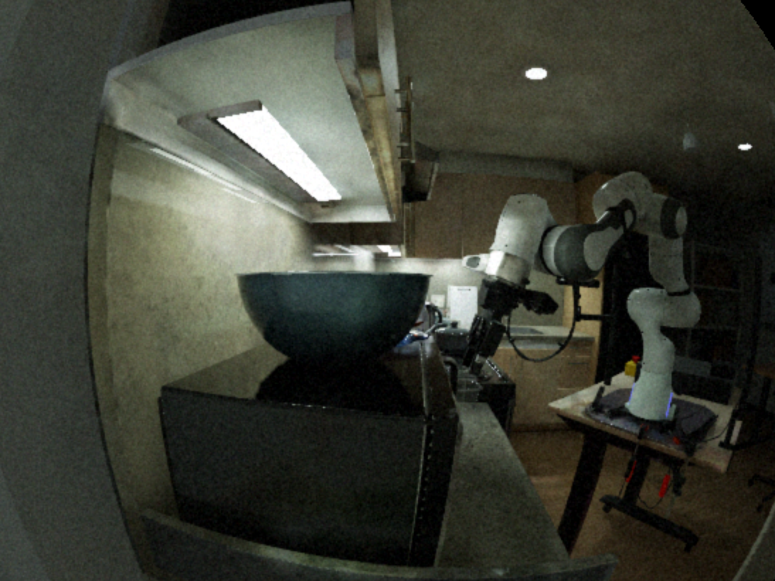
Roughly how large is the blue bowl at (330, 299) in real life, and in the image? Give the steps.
Actual size: about 22.3 cm
Edge pixels: (249, 318), (417, 318)
Size in the image = 417 - 249 = 168 px
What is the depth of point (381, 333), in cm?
43.1
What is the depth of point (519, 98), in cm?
168.2
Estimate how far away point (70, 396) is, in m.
0.294
